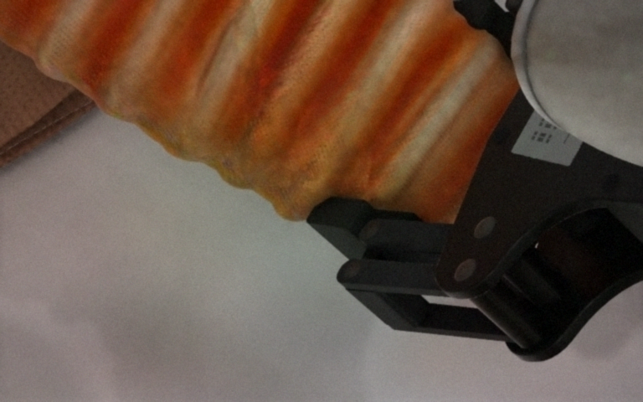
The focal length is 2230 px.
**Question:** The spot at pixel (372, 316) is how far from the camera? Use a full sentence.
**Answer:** The image puts the spot at pixel (372, 316) at a depth of 57.9 centimeters.

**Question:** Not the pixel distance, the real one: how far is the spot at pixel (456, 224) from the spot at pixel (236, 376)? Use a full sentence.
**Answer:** The segment joining the spot at pixel (456, 224) and the spot at pixel (236, 376) has a length of 15.0 centimeters.

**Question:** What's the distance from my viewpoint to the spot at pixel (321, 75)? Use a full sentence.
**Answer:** Relative to the camera, the spot at pixel (321, 75) sits at a depth of 48.1 centimeters.

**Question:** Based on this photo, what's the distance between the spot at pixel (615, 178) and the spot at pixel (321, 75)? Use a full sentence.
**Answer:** The straight-line distance between the spot at pixel (615, 178) and the spot at pixel (321, 75) is 8.9 centimeters.

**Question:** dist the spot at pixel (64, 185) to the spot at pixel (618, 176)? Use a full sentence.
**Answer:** The spot at pixel (64, 185) and the spot at pixel (618, 176) are 21.2 centimeters apart.

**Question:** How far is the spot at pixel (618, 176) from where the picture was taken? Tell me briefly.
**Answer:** The spot at pixel (618, 176) sits 41.4 centimeters from the camera.

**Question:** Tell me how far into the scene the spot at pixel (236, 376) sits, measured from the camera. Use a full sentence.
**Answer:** Measured from the camera, the spot at pixel (236, 376) is 57.8 centimeters away.

